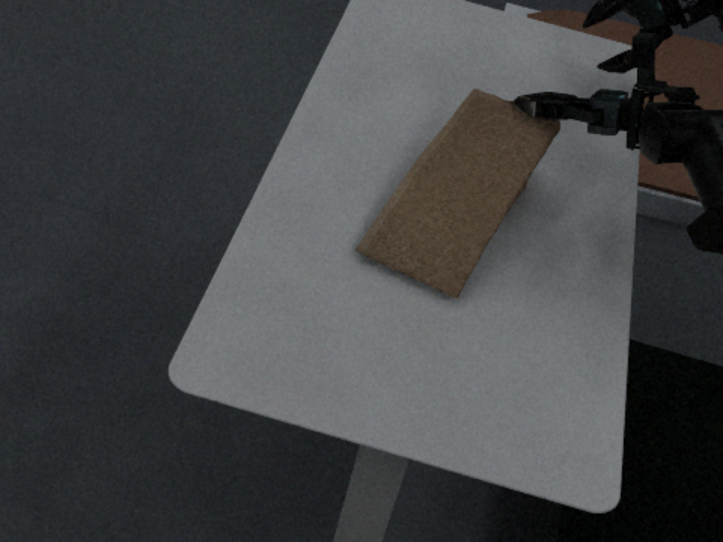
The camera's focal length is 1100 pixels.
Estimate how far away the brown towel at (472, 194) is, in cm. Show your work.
Real size: about 16.9 cm
Opposite edges: (415, 160), (505, 215)
Size in the image = sqrt((505 - 415)^2 + (215 - 160)^2) = 105 px
Distance = focal length * real size / size in the image = 1100 * 16.9 / 105 = 177.0 cm
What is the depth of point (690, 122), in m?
1.58
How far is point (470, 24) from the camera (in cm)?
218.9
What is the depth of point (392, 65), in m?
2.03
